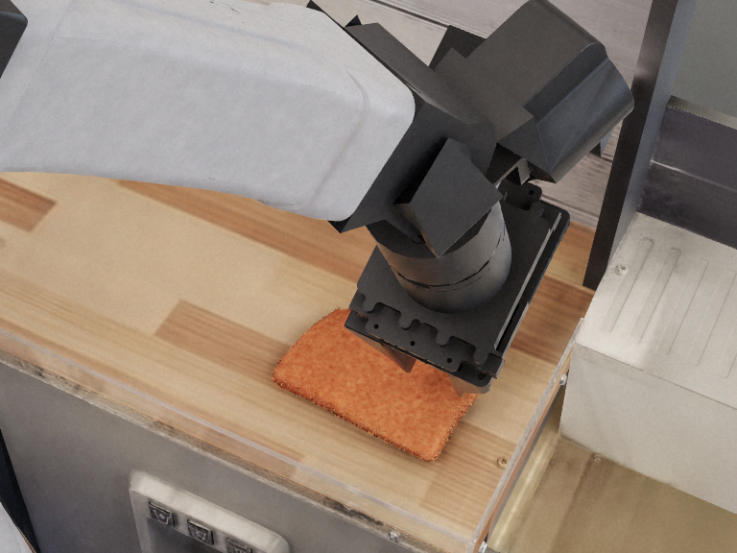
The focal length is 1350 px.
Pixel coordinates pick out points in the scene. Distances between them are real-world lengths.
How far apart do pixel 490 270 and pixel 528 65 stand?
10.5cm

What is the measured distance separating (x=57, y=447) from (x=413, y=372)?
0.913 feet

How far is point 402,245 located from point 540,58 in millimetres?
94

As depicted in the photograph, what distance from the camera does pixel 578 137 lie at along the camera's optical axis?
0.564 m

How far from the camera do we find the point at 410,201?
1.597ft

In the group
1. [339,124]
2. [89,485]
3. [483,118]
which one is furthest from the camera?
[89,485]

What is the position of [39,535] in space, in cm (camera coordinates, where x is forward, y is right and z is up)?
(104.5, -25.4, -20.0)

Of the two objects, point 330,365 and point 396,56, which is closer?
point 396,56

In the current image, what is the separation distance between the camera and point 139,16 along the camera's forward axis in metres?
0.374

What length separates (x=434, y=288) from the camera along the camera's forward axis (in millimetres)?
603

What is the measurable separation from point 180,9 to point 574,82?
0.689 ft

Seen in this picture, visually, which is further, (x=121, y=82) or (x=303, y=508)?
(x=303, y=508)

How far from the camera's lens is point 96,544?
1.003m

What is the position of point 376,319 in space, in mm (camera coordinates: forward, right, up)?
(662, 4, -21)

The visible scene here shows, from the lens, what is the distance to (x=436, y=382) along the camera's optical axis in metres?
0.765

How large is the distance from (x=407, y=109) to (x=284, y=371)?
33.3cm

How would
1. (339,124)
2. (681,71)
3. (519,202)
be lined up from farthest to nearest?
(681,71), (519,202), (339,124)

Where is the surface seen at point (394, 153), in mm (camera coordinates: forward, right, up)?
(471, 9, 43)

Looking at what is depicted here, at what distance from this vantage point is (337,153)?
45.5 cm

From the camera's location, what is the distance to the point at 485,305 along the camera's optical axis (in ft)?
2.129

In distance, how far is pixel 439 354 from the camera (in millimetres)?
652

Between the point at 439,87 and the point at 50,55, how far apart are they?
0.634ft

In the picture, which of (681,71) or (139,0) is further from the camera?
(681,71)
